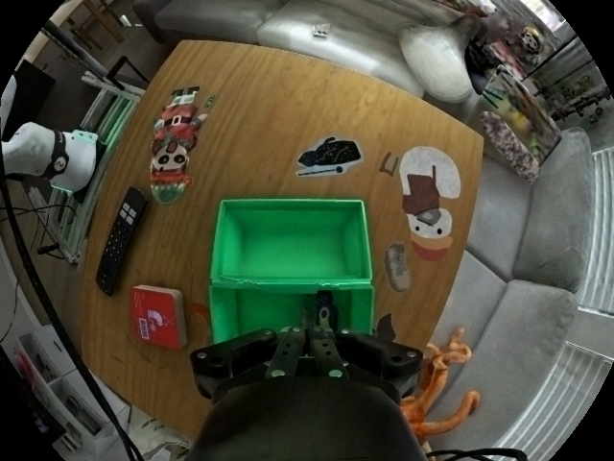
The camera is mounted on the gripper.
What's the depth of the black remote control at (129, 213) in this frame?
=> approx. 228 mm
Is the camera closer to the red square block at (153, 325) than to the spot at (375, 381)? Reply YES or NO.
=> NO
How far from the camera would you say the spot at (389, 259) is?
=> approx. 244 mm
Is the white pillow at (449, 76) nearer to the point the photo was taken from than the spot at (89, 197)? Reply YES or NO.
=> NO
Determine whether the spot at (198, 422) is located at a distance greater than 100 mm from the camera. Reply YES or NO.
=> YES
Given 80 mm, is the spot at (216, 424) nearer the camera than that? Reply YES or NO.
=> YES
